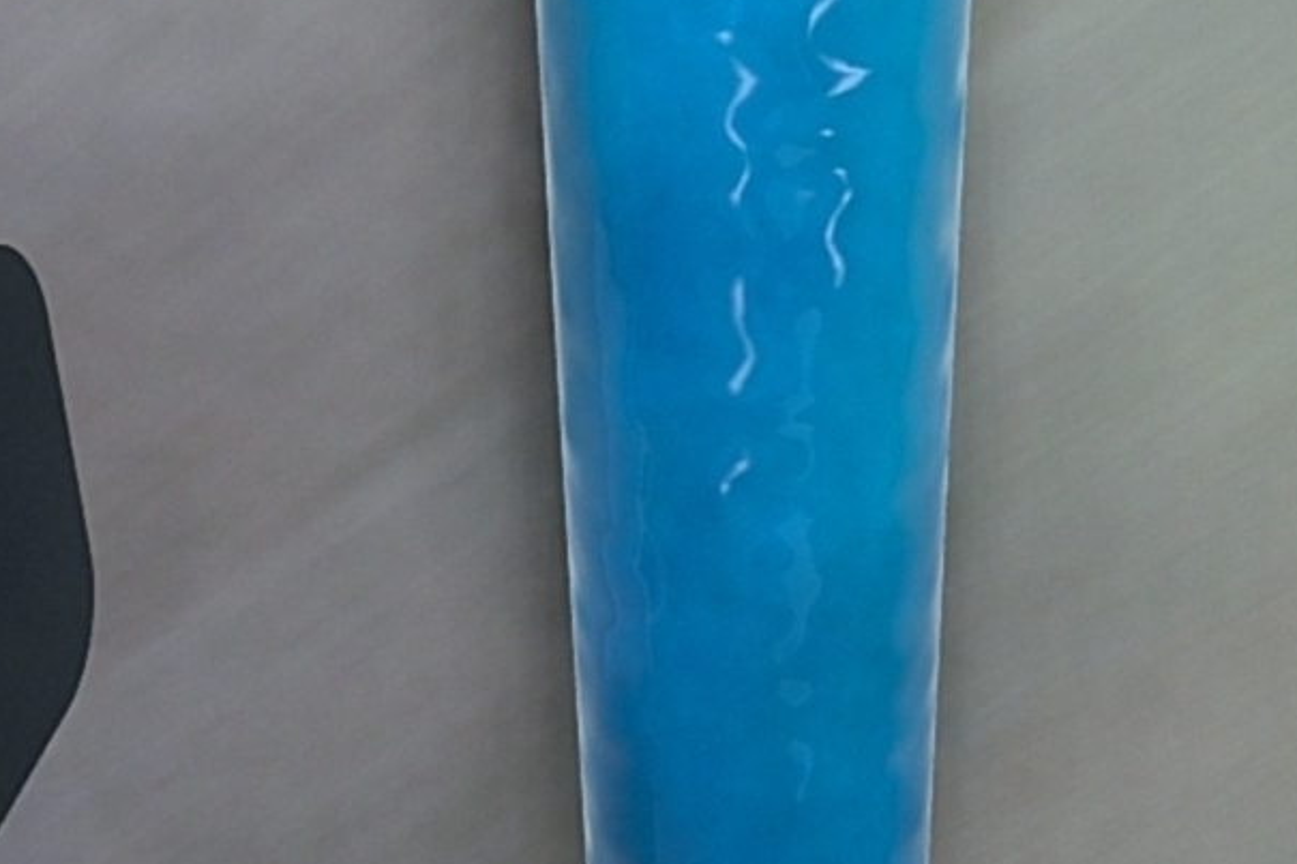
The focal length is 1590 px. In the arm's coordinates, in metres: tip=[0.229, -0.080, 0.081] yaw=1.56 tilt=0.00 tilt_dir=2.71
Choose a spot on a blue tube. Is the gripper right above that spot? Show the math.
Blue tube: pixel (802, 477)
Spot straight below the gripper: (779, 4)
Error right in the picture: about 0.003 m
Error up in the picture: about -0.050 m
Picture right, in the arm's axes = (cos(yaw), sin(yaw)) = (cos(1.56), sin(1.56)) = (0.011, 1.000)
Picture up, in the arm's axes = (-sin(yaw), cos(yaw)) = (-1.000, 0.011)
Move = error right * picture right + error up * picture up = 0.003 * (0.011, 1.000) + (-0.050) * (-1.000, 0.011) = (0.050, 0.002) m
Target = tip + move = (0.229, -0.080) + (0.050, 0.002) = (0.279, -0.078) m
Distance to move = sqrt(0.050^2 + 0.002^2) = 0.050 m
Lined up (within 0.02 m)? 0.050 >= 0.02, so no
